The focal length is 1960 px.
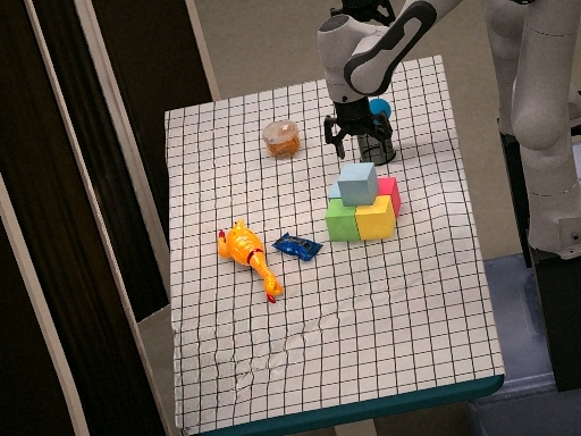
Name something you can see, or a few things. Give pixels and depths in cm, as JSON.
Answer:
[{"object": "green cube", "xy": [337, 218], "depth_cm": 441.1}, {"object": "orange rubber chicken", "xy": [246, 246], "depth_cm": 441.8}, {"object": "yellow cube", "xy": [377, 215], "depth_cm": 438.5}, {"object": "clear plastic jar", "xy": [284, 149], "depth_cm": 478.9}, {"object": "light blue cube", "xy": [359, 193], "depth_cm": 440.2}, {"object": "pink cube", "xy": [390, 183], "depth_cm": 447.1}]

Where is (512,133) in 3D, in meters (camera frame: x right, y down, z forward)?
(0.524, -0.200, 4.633)

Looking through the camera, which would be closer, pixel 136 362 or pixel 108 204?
pixel 136 362

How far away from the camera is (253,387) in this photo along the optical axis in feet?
13.30

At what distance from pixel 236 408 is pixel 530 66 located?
91.7 cm

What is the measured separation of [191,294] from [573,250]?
860 millimetres

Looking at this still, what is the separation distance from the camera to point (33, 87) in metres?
4.13

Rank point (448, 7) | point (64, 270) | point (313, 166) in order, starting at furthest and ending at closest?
1. point (313, 166)
2. point (64, 270)
3. point (448, 7)

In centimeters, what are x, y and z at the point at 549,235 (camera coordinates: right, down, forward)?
(55.3, 3.7, 418.4)

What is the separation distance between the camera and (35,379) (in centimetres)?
359.9

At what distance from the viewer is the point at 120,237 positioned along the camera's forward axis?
203.99 inches

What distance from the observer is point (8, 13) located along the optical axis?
4038mm

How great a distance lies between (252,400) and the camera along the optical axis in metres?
4.02

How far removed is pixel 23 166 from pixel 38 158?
0.05 meters

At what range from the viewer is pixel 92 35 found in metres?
4.92

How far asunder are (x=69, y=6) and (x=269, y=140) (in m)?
0.60

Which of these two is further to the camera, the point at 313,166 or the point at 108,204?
the point at 108,204

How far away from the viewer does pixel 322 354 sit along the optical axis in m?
4.11
